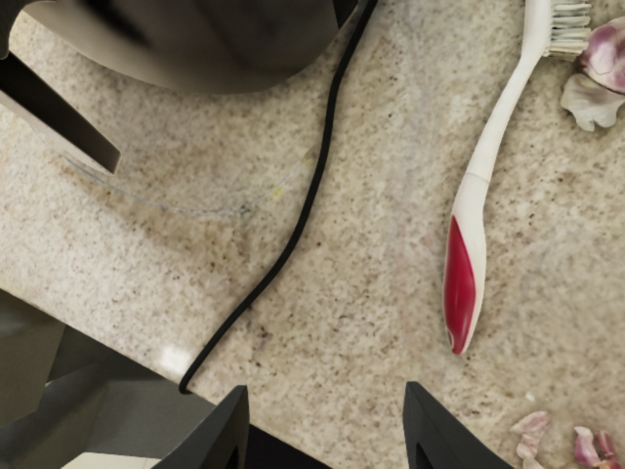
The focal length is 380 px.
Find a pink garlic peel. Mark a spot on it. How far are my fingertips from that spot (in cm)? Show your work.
Where the fingertips would meet: at (325, 401), depth ≈ 10.8 cm
Pink garlic peel: at (534, 421), depth ≈ 23.8 cm
Ahead = object depth − fingertip depth = 23.8 − 10.8 = 13.0 cm
Right of the fingertips ≈ 13.4 cm
Down from the fingertips ≈ 6.9 cm
Distance = √(ahead² + right² + down²) = √(13.0² + 13.4² + 6.9²) = 19.9 cm
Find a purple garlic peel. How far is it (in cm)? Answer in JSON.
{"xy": [585, 444], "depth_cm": 23.0}
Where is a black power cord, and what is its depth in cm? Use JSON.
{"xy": [339, 71], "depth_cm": 26.0}
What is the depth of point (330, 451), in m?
0.271
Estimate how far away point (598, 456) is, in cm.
23.0
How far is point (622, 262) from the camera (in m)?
0.230
